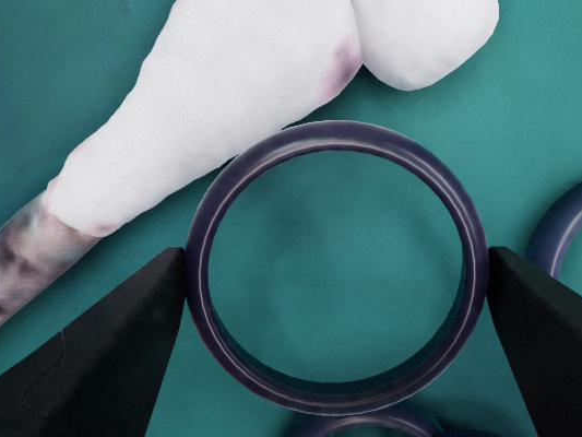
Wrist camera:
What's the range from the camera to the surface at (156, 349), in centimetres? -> 9.0cm
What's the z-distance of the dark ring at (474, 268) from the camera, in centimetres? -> 9.7cm
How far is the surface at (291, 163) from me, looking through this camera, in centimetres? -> 15.1cm
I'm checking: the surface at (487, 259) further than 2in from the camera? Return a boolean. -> True
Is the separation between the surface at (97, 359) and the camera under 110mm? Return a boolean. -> True
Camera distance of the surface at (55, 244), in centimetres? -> 13.8cm
